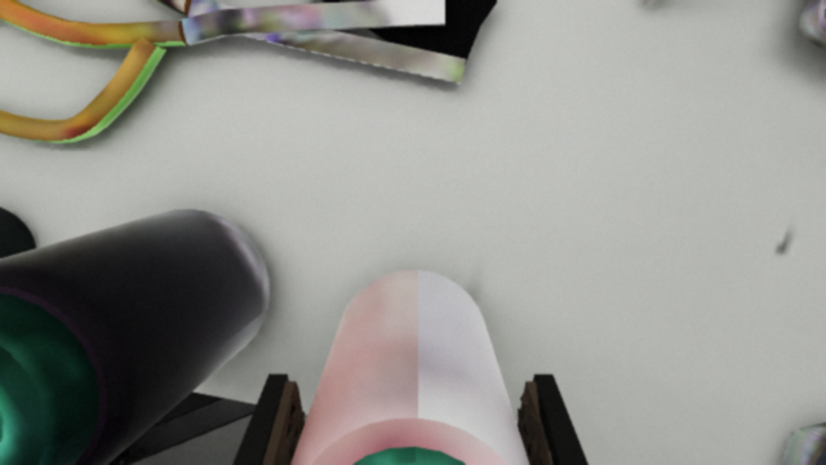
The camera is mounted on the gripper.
[request] The orange handled scissors at 289,27 — how far ahead of the fingertips along the approach axis?
[reply] 0.121 m
[request] The gripper must shift which way to line up with the orange handled scissors at 289,27, left or right?
[reply] left
